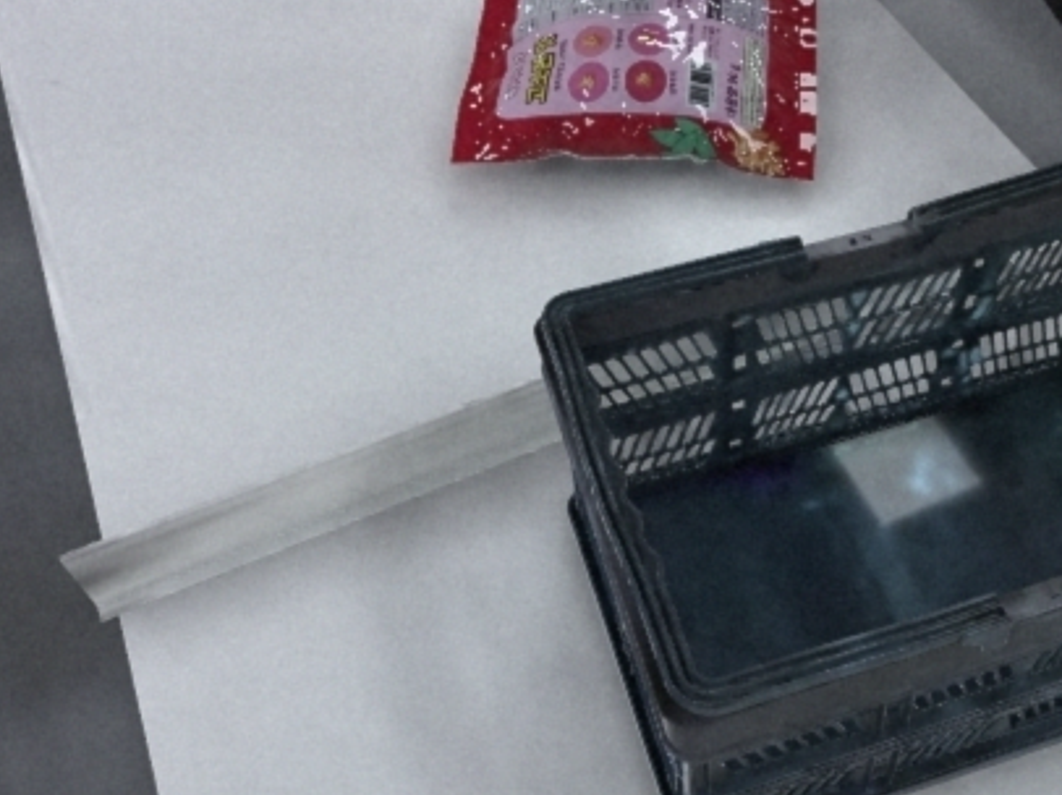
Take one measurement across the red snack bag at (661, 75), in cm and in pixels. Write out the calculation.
Real span ≈ 22.9 cm
Edges: (471, 67), (815, 83)
Apparent span = √((815 - 471)² + (83 - 67)²) = 344 px
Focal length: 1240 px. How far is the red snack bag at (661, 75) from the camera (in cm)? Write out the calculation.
Depth = focal length · real span / apparent span = 1240 · 22.9 / 344 = 82.5 cm
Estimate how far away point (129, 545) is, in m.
0.60
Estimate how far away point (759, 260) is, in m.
0.54
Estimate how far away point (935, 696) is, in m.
0.58
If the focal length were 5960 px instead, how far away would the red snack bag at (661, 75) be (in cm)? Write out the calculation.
Depth = focal length · real span / apparent span = 5960 · 22.9 / 344 = 396.8 cm
